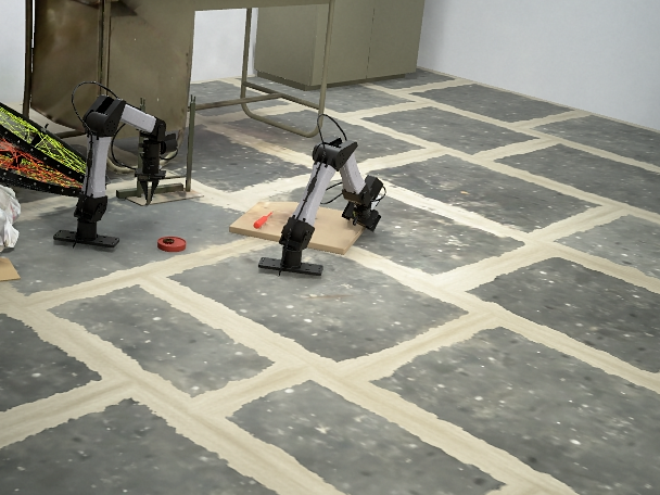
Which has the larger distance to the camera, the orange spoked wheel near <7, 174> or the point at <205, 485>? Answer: orange spoked wheel near <7, 174>
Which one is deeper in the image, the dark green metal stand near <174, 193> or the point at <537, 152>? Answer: point at <537, 152>
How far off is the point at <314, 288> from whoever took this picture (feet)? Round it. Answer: 11
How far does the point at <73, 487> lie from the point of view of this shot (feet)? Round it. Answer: 7
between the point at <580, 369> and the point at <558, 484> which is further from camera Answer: point at <580, 369>
